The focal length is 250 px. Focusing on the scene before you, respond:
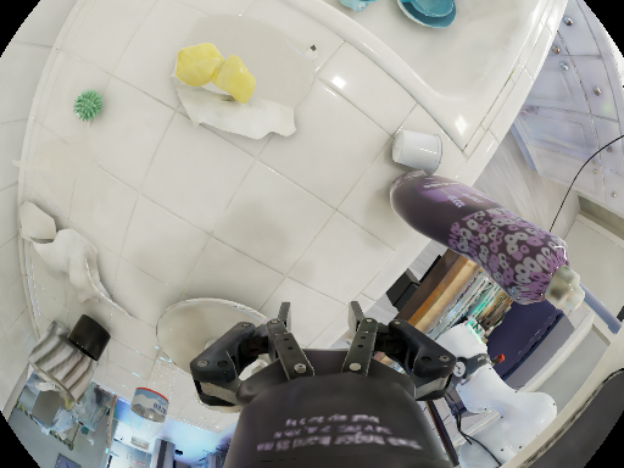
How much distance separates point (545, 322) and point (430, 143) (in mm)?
738

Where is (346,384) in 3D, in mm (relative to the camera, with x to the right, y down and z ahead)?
(11, 46, 65)

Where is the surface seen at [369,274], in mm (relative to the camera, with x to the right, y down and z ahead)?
(83, 59, 346)

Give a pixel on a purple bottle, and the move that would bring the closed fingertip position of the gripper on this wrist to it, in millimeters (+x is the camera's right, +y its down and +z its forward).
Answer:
(457, 206), offset (114, -88, -24)

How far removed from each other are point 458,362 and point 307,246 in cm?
51.2

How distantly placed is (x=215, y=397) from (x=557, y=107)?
147.4cm

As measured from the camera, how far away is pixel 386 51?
0.216 metres

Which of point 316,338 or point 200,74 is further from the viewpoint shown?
point 316,338

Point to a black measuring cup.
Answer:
[93,343]

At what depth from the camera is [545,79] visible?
1.868ft

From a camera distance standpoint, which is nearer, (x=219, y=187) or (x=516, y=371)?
(x=219, y=187)

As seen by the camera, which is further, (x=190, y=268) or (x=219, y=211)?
(x=190, y=268)

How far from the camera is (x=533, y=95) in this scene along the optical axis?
2.379 ft

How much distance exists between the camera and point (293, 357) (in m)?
0.109

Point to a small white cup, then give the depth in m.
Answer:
(412, 148), 0.234 m

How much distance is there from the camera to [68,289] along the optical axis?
0.961 ft

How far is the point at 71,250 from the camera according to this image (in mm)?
252

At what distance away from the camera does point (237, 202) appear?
0.277 m

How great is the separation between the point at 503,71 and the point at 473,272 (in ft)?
1.596

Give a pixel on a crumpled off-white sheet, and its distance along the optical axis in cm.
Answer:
[38, 227], 22.1 cm

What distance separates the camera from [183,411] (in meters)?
0.489
